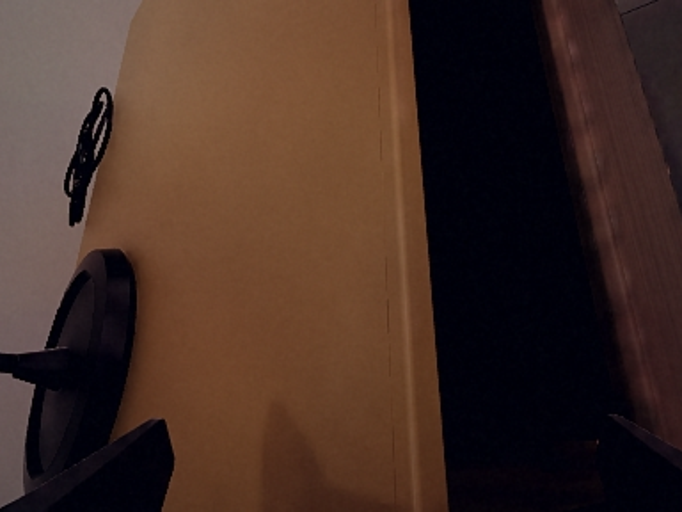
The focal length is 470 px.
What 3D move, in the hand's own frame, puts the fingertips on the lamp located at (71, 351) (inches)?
7.5 left; 3.5 down; 6.3 forward
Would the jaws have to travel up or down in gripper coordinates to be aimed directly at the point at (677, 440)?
down
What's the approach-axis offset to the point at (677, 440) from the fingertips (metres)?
0.010
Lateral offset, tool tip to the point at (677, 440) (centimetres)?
7.7 right
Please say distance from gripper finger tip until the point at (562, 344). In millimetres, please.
153
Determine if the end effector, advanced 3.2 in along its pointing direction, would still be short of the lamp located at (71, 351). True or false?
true
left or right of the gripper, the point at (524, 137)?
right
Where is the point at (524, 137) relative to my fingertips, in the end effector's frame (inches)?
3.4 right; 1.3 up; 7.9 forward
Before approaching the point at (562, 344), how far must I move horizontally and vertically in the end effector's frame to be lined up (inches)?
3.5 right; 2.0 down
